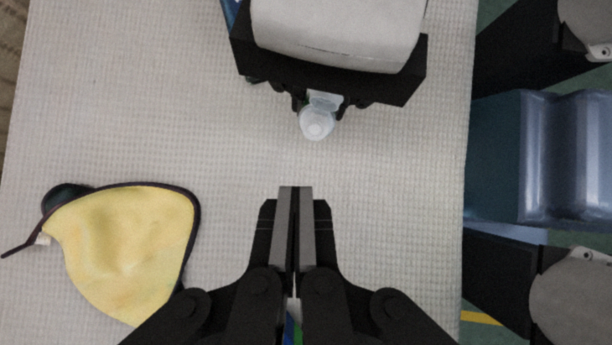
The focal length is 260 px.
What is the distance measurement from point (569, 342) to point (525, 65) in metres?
0.49

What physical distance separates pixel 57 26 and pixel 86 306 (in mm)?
447

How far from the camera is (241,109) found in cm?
41.6

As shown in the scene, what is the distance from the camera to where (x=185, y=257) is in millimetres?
396

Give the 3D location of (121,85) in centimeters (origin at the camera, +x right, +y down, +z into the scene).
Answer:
(-29.7, -14.0, 41.2)

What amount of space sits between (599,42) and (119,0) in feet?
2.58

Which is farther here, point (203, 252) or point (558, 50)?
point (558, 50)

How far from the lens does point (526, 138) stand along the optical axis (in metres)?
0.48

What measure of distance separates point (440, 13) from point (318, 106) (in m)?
0.36

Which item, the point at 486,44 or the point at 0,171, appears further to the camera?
the point at 0,171

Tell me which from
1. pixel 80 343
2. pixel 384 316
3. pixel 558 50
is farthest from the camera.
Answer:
pixel 558 50

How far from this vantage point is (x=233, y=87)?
41.8 centimetres

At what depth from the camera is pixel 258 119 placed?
0.42m

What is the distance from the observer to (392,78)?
0.12 m

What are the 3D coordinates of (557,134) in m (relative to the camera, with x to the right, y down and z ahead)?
(0.442, -0.066, 0.450)

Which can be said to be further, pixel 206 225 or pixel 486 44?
pixel 486 44

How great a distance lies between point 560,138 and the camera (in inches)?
17.48

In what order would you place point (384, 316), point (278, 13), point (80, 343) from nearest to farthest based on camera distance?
point (384, 316)
point (278, 13)
point (80, 343)

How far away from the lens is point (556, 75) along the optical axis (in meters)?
0.54

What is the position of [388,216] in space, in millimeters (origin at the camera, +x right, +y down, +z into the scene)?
(133, 72, 411)

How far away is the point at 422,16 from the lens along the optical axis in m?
0.09

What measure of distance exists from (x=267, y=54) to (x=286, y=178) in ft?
0.98

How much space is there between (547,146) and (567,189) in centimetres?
8.6
